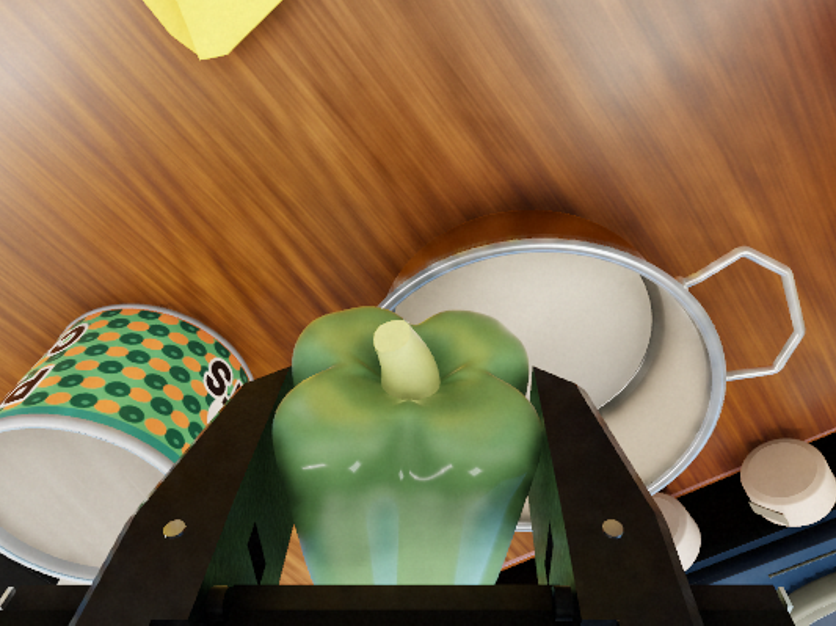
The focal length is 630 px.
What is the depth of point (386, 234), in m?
0.177
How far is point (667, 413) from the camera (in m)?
0.184
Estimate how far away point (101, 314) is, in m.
0.186
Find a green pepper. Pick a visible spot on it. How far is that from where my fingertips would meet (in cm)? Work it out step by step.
Where the fingertips would meet: at (414, 417), depth ≈ 11.9 cm
Green pepper: at (380, 413), depth ≈ 9.5 cm
Forward = object depth - fingertip depth = 9.5 - 11.9 = -2.4 cm
Right of the fingertips ≈ -0.4 cm
Down from the fingertips ≈ -0.5 cm
Straight-line distance = sqrt(forward^2 + right^2 + down^2) = sqrt((-2.4)^2 + (-0.4)^2 + (-0.5)^2) = 2.5 cm
